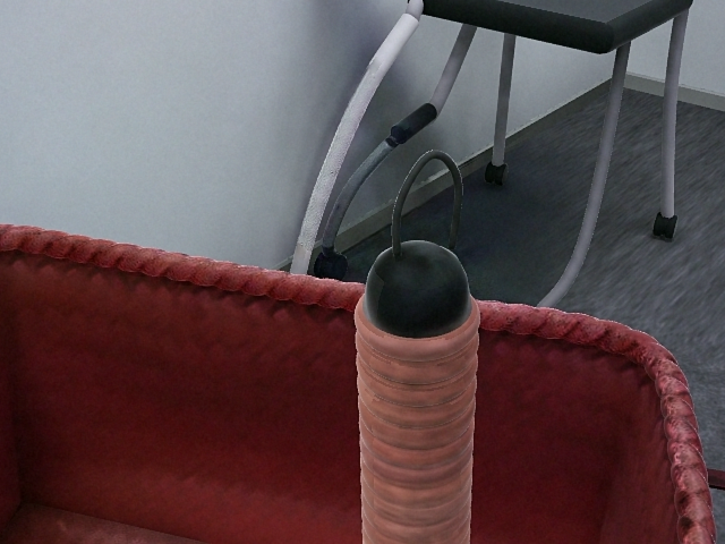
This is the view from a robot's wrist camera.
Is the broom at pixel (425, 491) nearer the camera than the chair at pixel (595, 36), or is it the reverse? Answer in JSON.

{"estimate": "broom"}

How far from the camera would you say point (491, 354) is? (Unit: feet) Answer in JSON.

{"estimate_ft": 1.6}

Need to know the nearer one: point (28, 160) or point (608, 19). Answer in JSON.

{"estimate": "point (28, 160)"}

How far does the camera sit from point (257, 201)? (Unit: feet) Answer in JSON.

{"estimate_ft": 6.9}

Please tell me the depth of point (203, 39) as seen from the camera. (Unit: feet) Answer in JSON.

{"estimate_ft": 6.0}

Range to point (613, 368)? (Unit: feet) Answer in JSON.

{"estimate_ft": 1.5}

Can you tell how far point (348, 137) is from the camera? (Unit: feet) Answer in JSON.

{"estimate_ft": 6.8}

